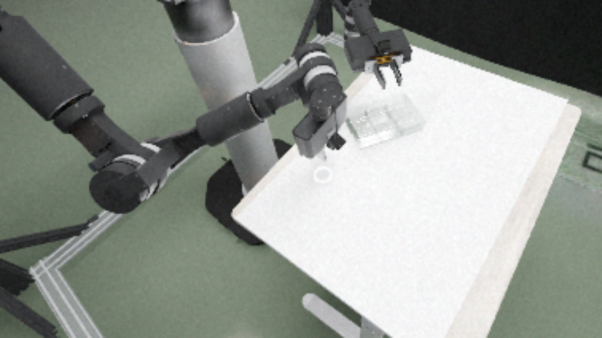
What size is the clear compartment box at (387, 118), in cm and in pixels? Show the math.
Physical size ≈ 23.1 cm
Edges: (348, 131), (436, 104)
Apparent size = √((436 − 348)² + (131 − 104)²) = 92 px
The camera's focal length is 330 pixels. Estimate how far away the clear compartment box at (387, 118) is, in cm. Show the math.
Depth = focal length × physical size ÷ apparent size = 330 × 23.1 ÷ 92 = 82.9 cm
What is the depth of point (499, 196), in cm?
76.4
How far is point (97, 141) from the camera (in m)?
0.519
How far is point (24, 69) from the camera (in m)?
0.458
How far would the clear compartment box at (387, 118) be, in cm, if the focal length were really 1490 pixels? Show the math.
Depth = focal length × physical size ÷ apparent size = 1490 × 23.1 ÷ 92 = 374.1 cm
